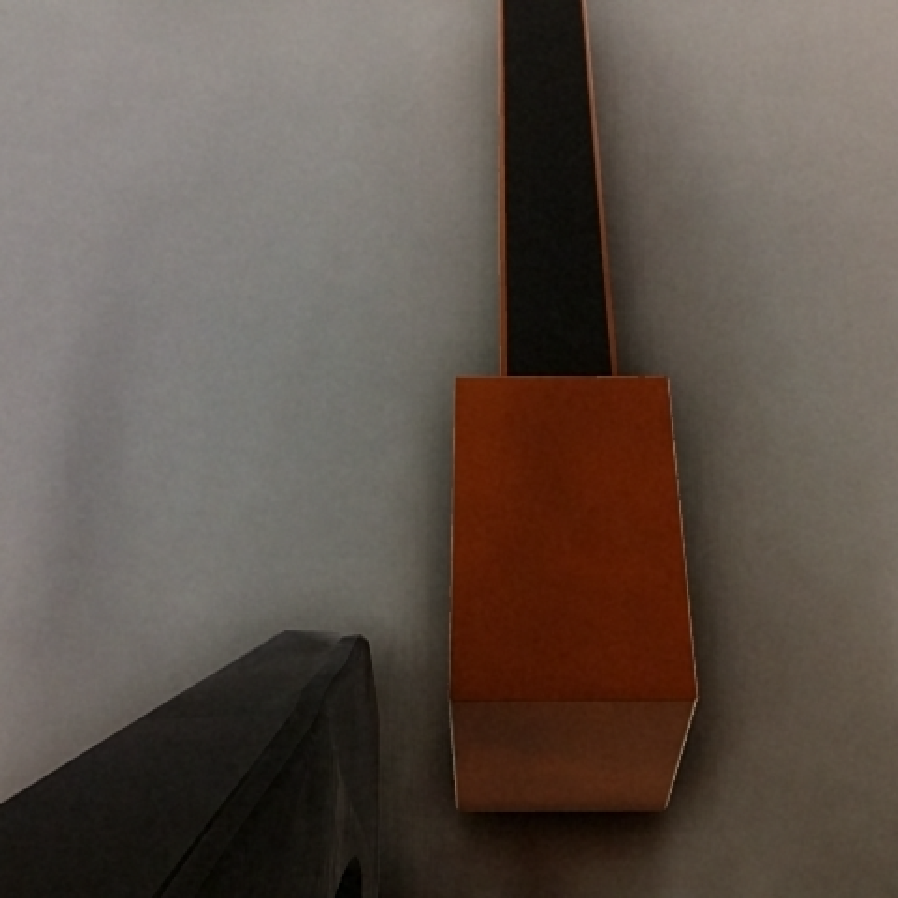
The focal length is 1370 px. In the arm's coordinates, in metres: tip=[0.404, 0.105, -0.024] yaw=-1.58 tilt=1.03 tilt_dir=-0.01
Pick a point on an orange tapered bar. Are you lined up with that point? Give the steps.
Orange tapered bar: at (558, 446)
Spot straight below the gripper: (622, 794)
Gap right in the picture ~ -0.005 m
Gap up in the picture ~ 0.016 m
Picture right, in the arm's axes = (cos(yaw), sin(yaw)) = (cos(-1.58), sin(-1.58)) = (-0.009, -1.000)
Picture up, in the arm's axes = (-sin(yaw), cos(yaw)) = (1.000, -0.009)
Move = gap right * picture right + gap up * picture up = -0.005 * (-0.009, -1.000) + 0.016 * (1.000, -0.009) = (0.016, 0.005) m
New position = tip + move = (0.404, 0.105) + (0.016, 0.005) = (0.420, 0.110) m
Distance to move = sqrt(0.016**2 + 0.005**2) = 0.017 m
Lined up (within 0.02 m)? 0.017 < 0.02, so yes
